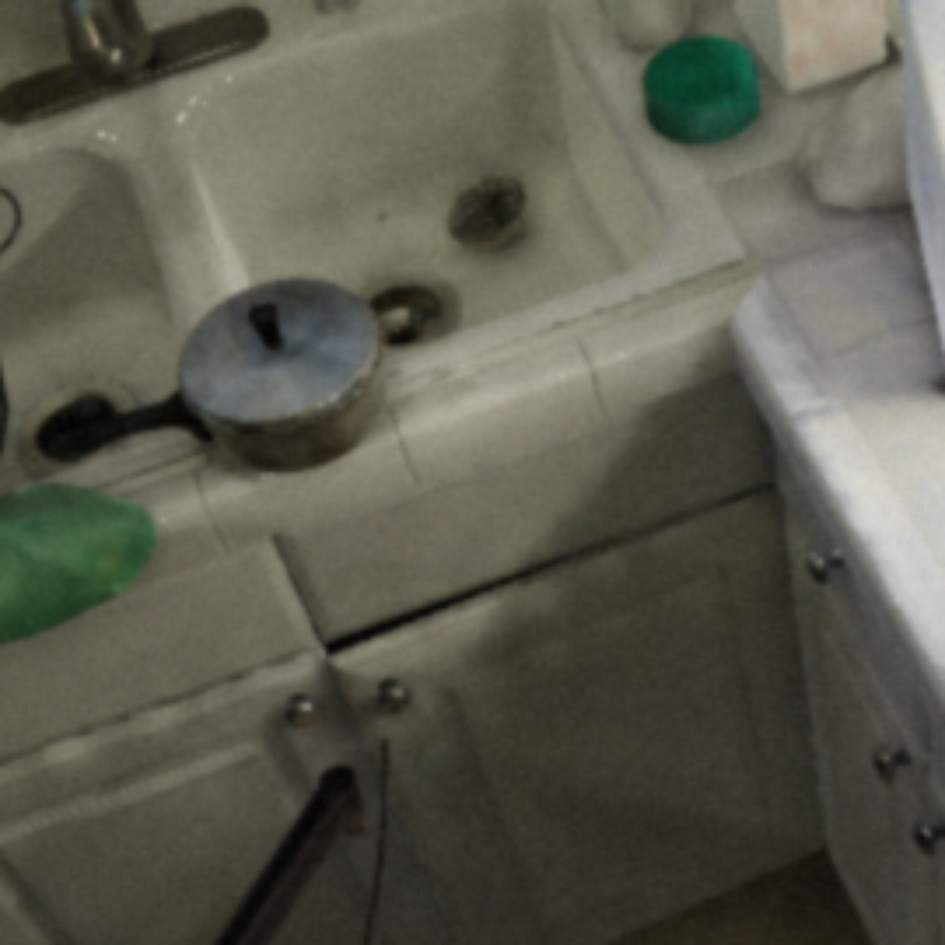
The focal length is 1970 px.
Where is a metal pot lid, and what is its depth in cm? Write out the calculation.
Pixel: (274, 372)
Endpoints: (178, 379), (377, 329)
Size in pixels = √((377 - 178)² + (379 - 329)²) = 205 px
True size ≈ 15.4 cm
Distance from the camera = focal length × true size / size in pixels = 1970 × 15.4 / 205 = 148.0 cm
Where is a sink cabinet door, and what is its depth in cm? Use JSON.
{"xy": [666, 645], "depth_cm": 180.7}
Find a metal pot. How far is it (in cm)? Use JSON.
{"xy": [372, 397], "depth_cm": 148.2}
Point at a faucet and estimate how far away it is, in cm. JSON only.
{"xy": [113, 36], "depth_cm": 154.9}
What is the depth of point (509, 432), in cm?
153.7
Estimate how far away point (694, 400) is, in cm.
159.1
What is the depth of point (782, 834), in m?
2.129
